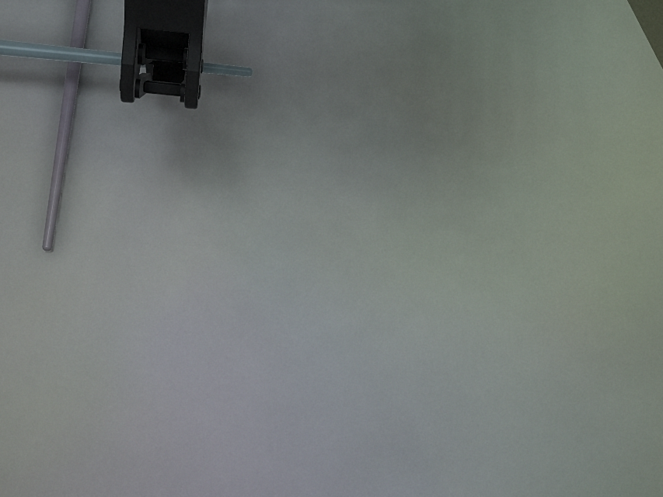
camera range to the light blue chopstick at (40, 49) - 37.2 cm
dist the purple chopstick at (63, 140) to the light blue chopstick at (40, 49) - 3.6 cm
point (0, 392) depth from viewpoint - 36.0 cm
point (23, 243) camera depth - 37.7 cm
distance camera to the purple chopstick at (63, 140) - 38.6 cm
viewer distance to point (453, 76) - 42.3 cm
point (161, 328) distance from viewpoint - 37.5 cm
